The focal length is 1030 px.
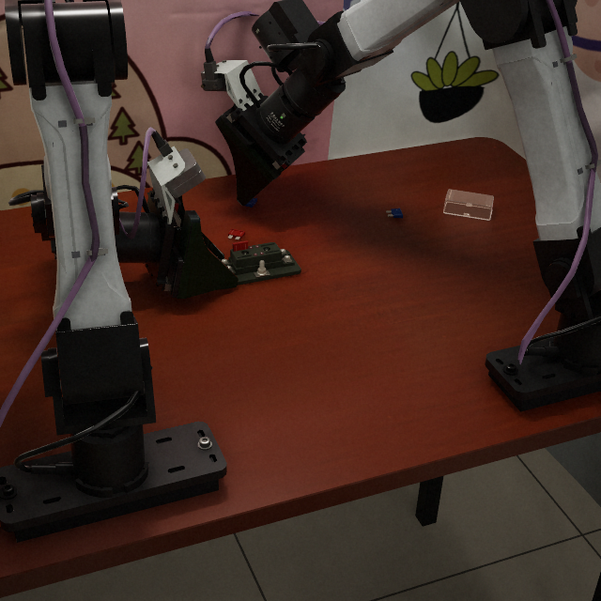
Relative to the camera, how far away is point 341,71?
113.5 cm

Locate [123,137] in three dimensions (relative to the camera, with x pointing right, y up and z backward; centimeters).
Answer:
(-22.9, 21.1, -132.9)

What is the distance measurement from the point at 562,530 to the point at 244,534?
0.59 metres

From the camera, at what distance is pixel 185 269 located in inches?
44.56

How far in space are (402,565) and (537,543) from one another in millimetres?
260

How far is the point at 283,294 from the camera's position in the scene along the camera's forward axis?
3.918 ft

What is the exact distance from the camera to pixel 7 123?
4.114ft

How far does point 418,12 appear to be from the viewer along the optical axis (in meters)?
1.04

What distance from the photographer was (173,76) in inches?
51.27

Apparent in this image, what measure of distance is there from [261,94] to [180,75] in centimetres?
10.8

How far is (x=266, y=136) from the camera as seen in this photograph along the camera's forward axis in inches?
49.18

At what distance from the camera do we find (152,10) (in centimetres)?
124.0

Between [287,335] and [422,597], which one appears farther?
[422,597]

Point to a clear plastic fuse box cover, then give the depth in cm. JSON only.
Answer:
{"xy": [470, 204], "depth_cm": 134.8}

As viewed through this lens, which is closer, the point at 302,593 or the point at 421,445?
the point at 421,445

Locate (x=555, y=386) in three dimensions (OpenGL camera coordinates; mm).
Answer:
(256, -86, -1030)

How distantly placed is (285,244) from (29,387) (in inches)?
15.27

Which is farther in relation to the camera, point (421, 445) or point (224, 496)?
point (421, 445)
